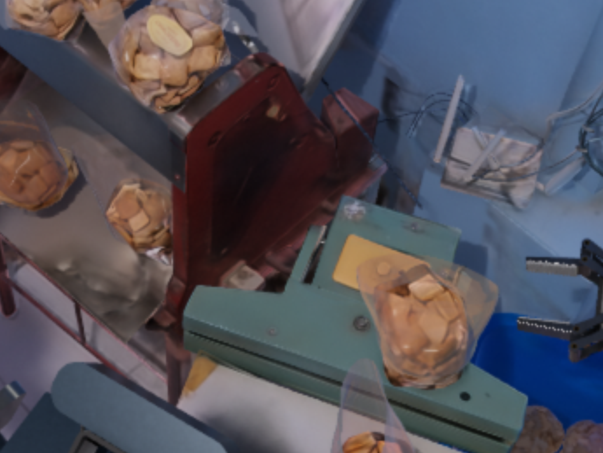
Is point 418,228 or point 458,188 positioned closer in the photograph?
point 418,228

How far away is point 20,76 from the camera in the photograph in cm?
203.2

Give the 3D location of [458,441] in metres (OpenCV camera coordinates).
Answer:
(0.202, 0.279, 1.611)

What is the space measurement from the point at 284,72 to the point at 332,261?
0.878 ft

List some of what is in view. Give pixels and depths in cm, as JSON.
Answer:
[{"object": "clear snack bag", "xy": [439, 334], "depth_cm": 143.6}, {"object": "big snack bag", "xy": [34, 4], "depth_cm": 150.9}]

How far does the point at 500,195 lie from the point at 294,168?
1.152 ft

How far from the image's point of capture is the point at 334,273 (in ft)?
5.459

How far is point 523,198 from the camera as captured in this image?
196.8 centimetres

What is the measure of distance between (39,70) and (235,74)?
0.317 m

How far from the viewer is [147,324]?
187.3 centimetres

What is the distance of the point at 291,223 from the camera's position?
197.5 centimetres

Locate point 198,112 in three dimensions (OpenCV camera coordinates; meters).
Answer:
(-0.130, -0.143, 1.518)

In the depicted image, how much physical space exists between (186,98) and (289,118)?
0.799 ft

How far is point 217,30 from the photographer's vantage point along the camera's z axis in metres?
1.488

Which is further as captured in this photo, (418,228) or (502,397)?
(418,228)

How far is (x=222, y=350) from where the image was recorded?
1.640m

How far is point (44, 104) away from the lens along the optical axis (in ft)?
6.767
